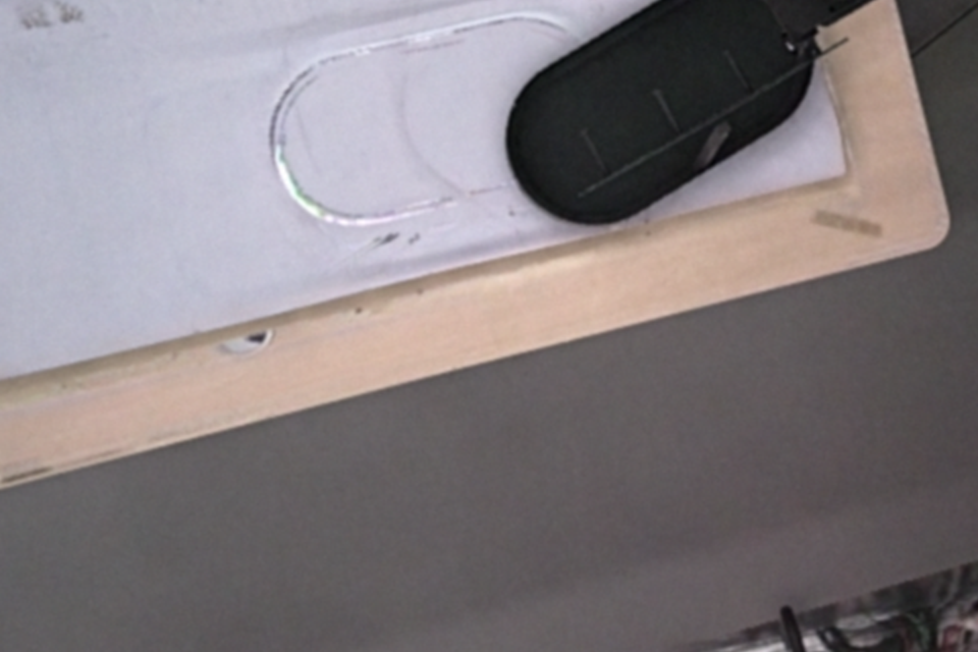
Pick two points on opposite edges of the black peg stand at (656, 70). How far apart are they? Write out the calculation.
Physical size ≈ 15.6 cm
Opposite edges: (624, 18), (715, 166)
Apparent size = √((715 − 624)² + (166 − 18)²) = 174 px
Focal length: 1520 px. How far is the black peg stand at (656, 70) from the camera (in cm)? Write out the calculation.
Distance from the camera = focal length × physical size ÷ apparent size = 1520 × 15.6 ÷ 174 = 136.3 cm
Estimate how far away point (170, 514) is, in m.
1.898
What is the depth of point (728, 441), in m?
2.014
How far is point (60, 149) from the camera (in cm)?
128.8
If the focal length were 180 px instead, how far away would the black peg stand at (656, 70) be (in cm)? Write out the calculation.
Distance from the camera = focal length × physical size ÷ apparent size = 180 × 15.6 ÷ 174 = 16.1 cm
